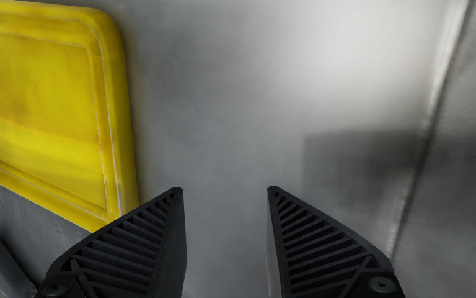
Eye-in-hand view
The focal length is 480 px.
up or down, tool frame, gripper line to point x=212, y=231, how far
a. down 0.03 meters b. up 0.03 meters
Answer:
a
Current distance from fingertips to point x=161, y=157?
a. 0.04 meters b. 0.08 meters c. 0.30 meters d. 0.15 meters
Answer:
b
distance gripper fingertips→point x=79, y=0?
a. 0.05 meters b. 0.08 meters c. 0.13 meters
Answer:
c
How much more forward travel do the fingers need to be level with point x=212, y=231? I need it in metres. No need to be exact.
Answer:
0.05 meters
